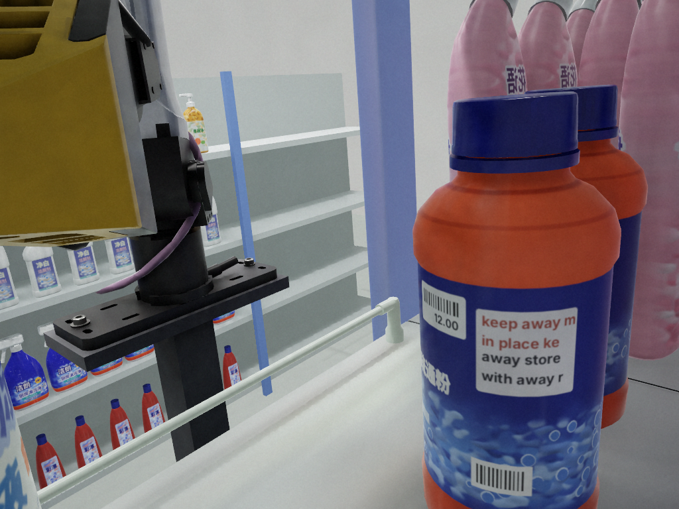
The surface at (x=469, y=443) is how far from the camera?
18.8 centimetres
Estimate the camera's range to the orange bottle at pixel (x=536, y=297).
16.3 centimetres
Between the orange bottle at pixel (x=536, y=297) and the white guard rail at pixel (x=75, y=477), how far is it?
19.5 centimetres
Give the depth of the white guard rail at pixel (x=75, y=477) relative to the camera.
21.6 centimetres
How far from the camera would you say the surface at (x=513, y=429) is?
17.8 centimetres
Of the surface at (x=500, y=141) and the surface at (x=623, y=18), which is a longer way from the camera?
the surface at (x=623, y=18)
What is the distance between the surface at (x=513, y=429) and the surface at (x=465, y=56), measured point to point?
25.4 centimetres
